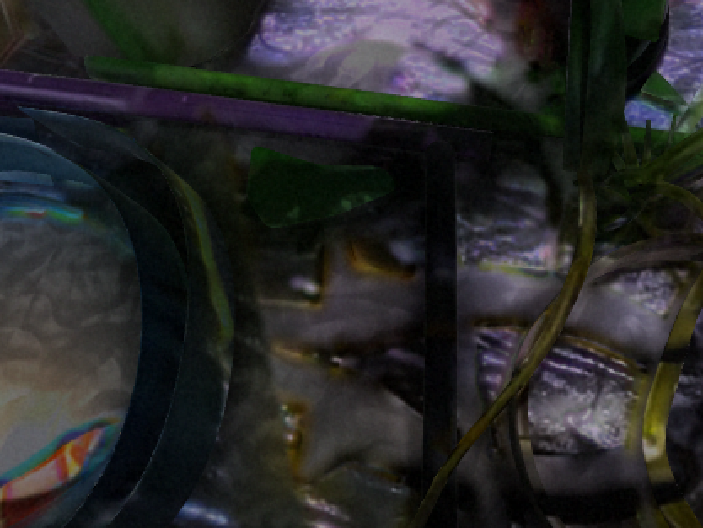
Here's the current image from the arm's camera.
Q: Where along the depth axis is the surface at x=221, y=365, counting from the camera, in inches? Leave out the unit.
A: 4.3
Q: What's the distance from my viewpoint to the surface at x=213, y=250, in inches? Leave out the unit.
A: 4.6
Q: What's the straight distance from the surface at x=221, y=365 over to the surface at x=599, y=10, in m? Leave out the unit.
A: 0.107
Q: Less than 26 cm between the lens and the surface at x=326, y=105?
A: Yes.
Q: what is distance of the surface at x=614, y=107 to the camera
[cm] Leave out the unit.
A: 10.3
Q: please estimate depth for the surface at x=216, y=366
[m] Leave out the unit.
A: 0.108
